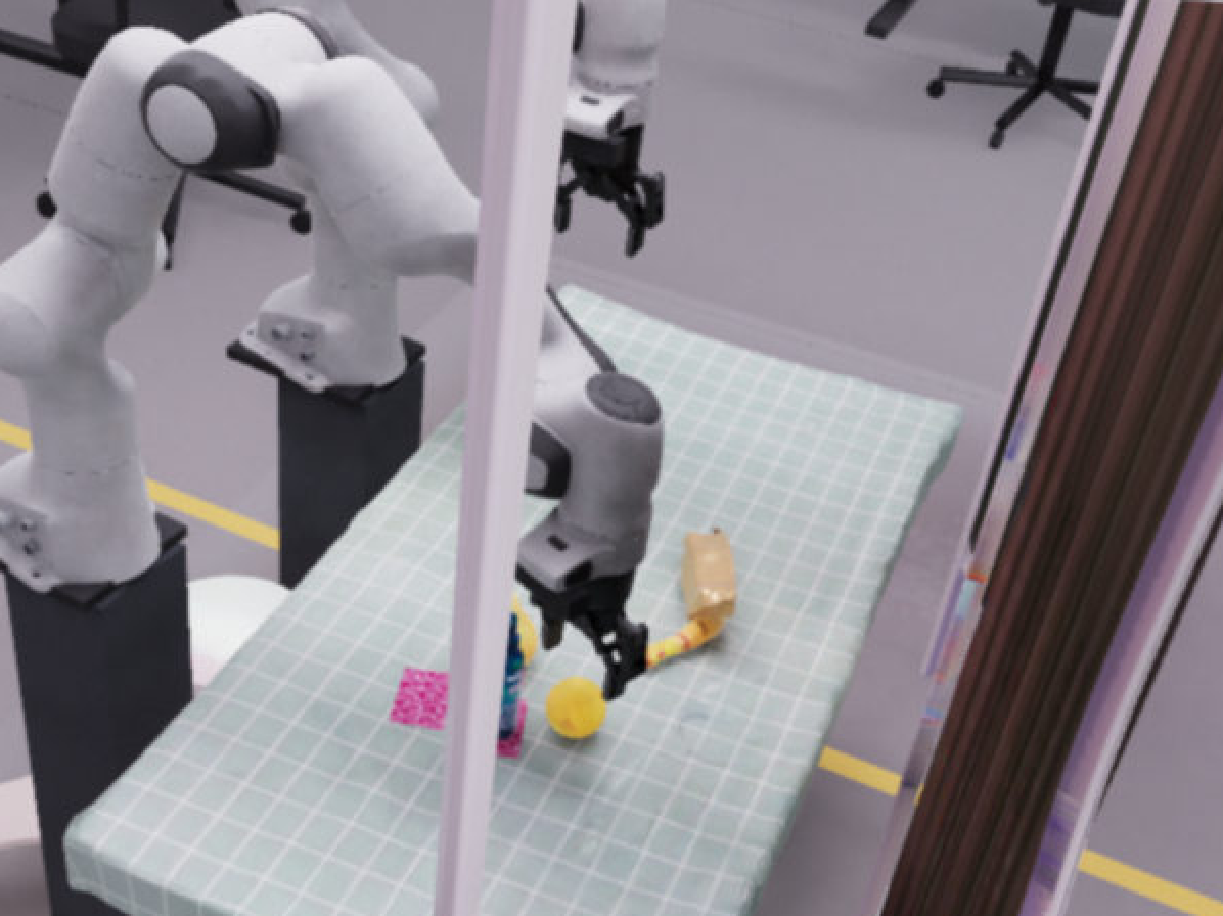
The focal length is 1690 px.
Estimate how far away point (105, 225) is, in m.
1.570
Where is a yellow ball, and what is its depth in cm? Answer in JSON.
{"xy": [571, 718], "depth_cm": 171.6}
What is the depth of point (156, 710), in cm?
201.0
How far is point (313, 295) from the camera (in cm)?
215.6
